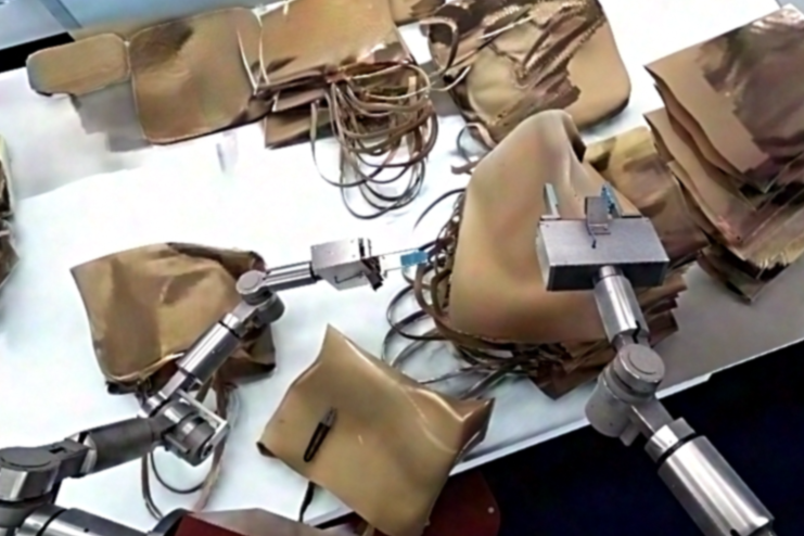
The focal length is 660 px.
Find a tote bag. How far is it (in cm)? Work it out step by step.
Position in the image: (303, 39)
Edge pixels: (260, 49), (391, 16)
Size in the image = √((391 − 260)² + (49 − 16)²) = 135 px
Actual size ≈ 31.7 cm
Distance = focal length × actual size / size in the image = 660 × 31.7 / 135 = 155.0 cm
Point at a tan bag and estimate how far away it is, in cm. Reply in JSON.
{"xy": [381, 442], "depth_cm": 120.0}
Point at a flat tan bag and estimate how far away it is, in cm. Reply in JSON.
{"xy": [198, 93], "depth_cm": 154.4}
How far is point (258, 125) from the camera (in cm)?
154.1
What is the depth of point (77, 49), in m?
1.54
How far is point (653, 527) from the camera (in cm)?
189.5
